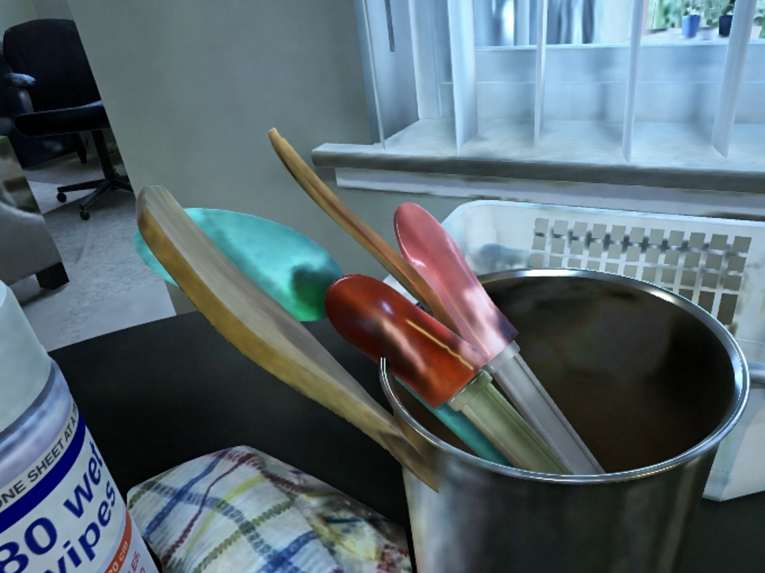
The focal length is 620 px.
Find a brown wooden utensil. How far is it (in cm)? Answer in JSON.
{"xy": [167, 223], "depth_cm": 17.3}
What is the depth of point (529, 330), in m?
0.325
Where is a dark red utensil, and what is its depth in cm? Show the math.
Location: (362, 306)
Edges: (329, 286), (548, 446)
Size in the image = √((548 - 329)² + (446 - 286)²) = 271 px
Actual size ≈ 11.7 cm
Depth = focal length · actual size / size in the image = 620 · 11.7 / 271 = 26.8 cm
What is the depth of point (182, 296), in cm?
96.4
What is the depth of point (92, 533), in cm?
25.4
